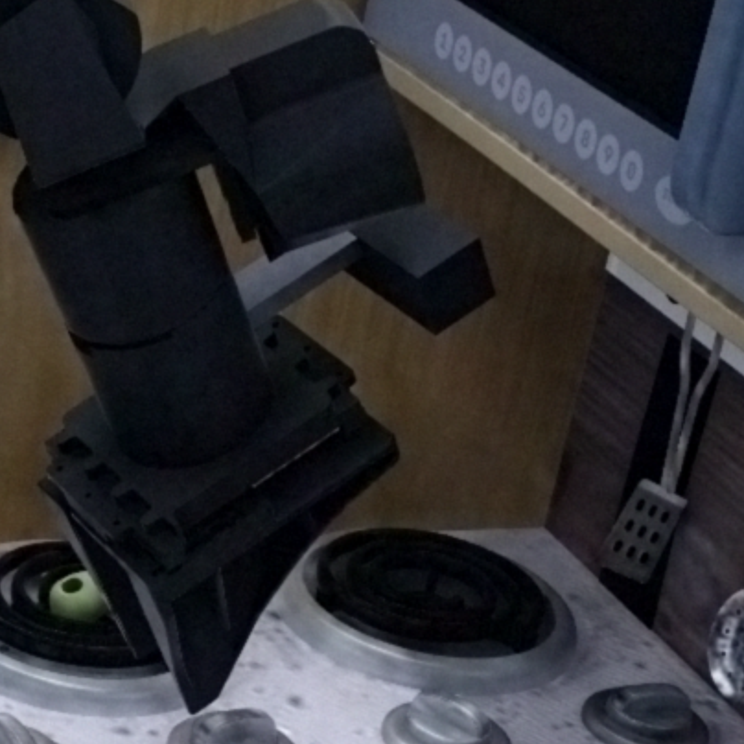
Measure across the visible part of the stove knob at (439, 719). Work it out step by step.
Actual size: about 3.6 cm
Opposite edges: (407, 709), (491, 737)
Size in pixels = sqrt((491 - 407)^2 + (737 - 709)^2) = 89 px
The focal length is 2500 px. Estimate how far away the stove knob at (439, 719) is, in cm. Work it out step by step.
Distance = focal length * actual size / size in pixels = 2500 * 3.6 / 89 = 101.1 cm
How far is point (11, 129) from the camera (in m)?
0.744
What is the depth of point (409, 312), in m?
0.831
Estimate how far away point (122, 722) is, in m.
1.005
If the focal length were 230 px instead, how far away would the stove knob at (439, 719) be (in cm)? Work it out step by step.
Distance = focal length * actual size / size in pixels = 230 * 3.6 / 89 = 9.3 cm
